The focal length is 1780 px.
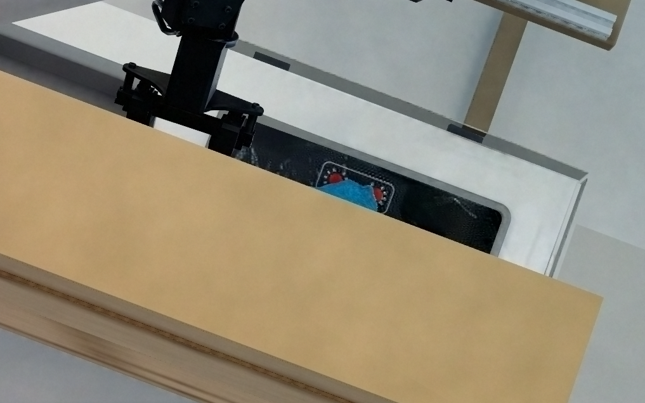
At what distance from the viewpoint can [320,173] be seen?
159.7cm

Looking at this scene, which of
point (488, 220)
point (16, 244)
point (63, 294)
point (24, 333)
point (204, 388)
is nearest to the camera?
point (16, 244)

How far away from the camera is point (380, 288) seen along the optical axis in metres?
1.152

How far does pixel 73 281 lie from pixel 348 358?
0.603 ft

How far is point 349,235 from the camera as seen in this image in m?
1.157

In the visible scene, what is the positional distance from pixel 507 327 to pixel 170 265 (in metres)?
0.222

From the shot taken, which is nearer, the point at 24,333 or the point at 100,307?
the point at 100,307

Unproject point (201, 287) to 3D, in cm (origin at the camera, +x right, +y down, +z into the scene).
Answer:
(-7.8, 5.5, 114.5)

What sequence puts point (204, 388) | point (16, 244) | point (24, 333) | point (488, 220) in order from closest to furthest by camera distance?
point (16, 244)
point (488, 220)
point (204, 388)
point (24, 333)

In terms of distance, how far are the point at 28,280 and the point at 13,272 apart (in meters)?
0.024

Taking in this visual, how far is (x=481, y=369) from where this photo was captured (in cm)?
114.8

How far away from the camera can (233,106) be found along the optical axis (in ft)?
4.006

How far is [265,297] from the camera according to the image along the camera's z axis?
1.147 metres

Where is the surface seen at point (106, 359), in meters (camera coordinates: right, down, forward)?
(-0.230, 0.169, 1.895)

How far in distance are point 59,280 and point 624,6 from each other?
0.663 meters

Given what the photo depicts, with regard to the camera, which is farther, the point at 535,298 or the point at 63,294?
the point at 63,294

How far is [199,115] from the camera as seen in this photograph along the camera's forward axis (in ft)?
4.055

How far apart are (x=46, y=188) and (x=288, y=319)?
178 millimetres

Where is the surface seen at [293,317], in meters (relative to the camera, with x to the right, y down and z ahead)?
(-0.019, 0.075, 1.146)

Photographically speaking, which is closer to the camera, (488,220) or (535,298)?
(535,298)

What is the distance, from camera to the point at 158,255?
1.147 meters

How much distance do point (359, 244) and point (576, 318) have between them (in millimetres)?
149

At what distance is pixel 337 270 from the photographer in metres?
1.152
